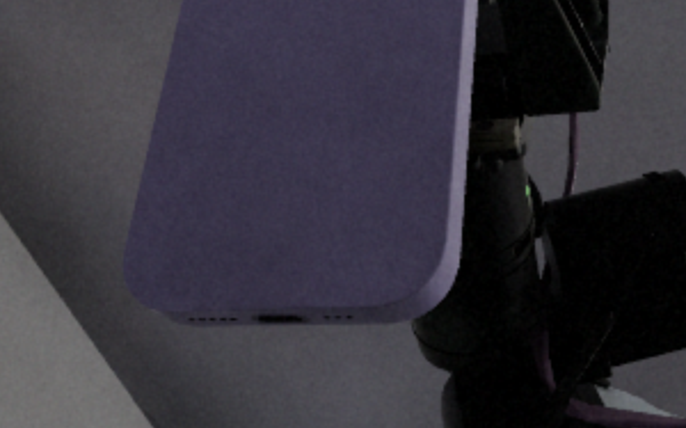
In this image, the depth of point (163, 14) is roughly 70.6 centimeters.
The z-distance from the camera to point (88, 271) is 74.1 centimeters.
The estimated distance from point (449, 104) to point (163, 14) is 55.7 centimeters.
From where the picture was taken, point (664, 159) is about 67.2 centimeters away.
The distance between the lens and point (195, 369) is 74.3 centimeters.
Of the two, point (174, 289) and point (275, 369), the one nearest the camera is point (174, 289).
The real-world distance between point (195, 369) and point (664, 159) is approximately 42.6 centimeters.
